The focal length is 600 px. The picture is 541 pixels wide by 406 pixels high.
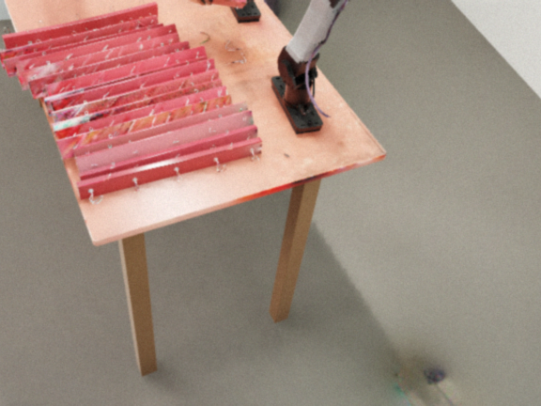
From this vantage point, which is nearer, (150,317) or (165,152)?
(165,152)

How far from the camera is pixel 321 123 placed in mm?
1433

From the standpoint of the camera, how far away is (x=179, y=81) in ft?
4.759

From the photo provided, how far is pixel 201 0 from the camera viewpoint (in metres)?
1.468

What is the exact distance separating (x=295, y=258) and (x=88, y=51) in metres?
0.792

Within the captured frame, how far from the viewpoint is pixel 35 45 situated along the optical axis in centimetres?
148.3

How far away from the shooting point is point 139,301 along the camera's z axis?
1.544 m

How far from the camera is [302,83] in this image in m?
1.412

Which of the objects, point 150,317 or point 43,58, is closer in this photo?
point 43,58

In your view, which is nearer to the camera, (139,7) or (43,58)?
(43,58)

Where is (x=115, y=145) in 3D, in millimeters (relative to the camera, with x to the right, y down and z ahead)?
(-334, -124, 1303)

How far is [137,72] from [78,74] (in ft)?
0.448

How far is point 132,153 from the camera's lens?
4.249 ft

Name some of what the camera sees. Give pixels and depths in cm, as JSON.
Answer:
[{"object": "red rail", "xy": [218, 154], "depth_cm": 132.0}]

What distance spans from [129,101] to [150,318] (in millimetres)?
589

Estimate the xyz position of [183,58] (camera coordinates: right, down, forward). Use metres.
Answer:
(-0.220, -0.366, 1.532)

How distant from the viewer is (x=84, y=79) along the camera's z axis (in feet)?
4.666

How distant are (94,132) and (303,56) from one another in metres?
0.486
